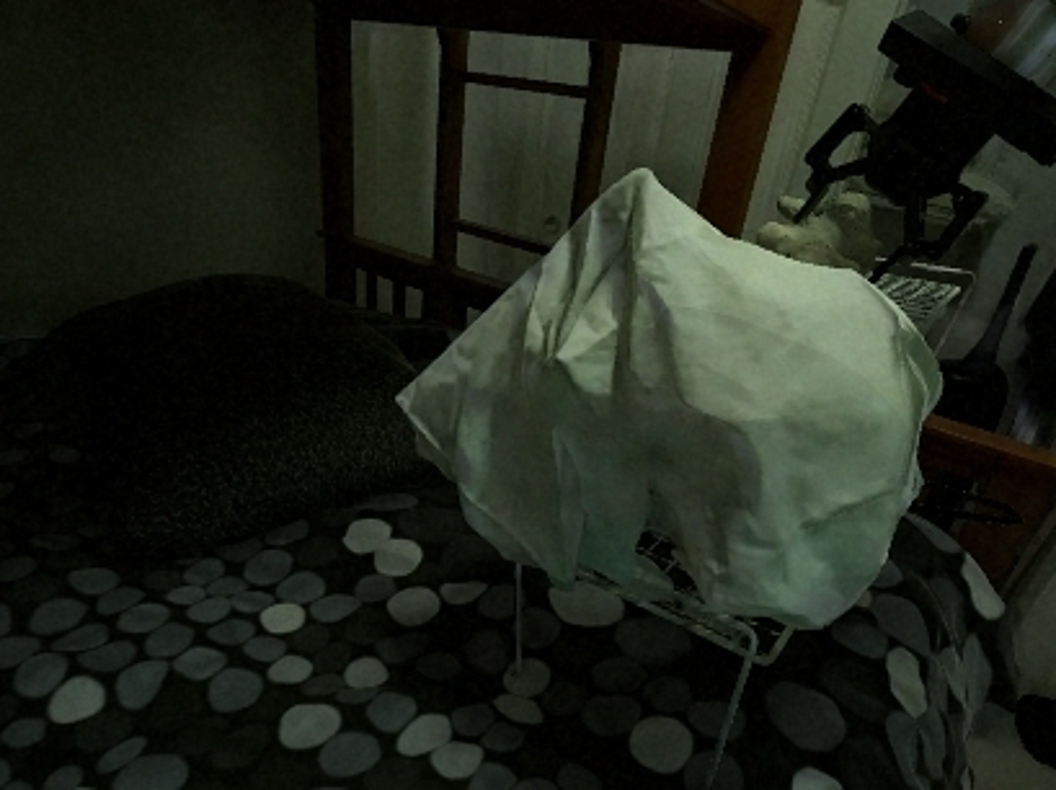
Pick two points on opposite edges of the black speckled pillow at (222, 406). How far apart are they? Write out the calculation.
True span ≈ 42.5 cm
Endpoints: (85, 451), (399, 350)
Apparent span = √((399 − 85)² + (451 − 350)²) = 330 px
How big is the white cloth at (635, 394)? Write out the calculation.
True span ≈ 32.6 cm
Endpoints: (480, 317), (895, 525)
Apparent span = √((895 − 480)² + (525 − 317)²) = 464 px
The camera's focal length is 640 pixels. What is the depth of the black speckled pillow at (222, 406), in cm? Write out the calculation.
Distance from the camera = focal length × true span / apparent span = 640 × 42.5 / 330 = 82.4 cm
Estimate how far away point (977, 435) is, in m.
0.968
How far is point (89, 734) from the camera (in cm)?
53.5
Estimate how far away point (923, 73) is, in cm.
45.3
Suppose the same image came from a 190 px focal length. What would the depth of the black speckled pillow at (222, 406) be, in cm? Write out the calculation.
Distance from the camera = focal length × true span / apparent span = 190 × 42.5 / 330 = 24.5 cm
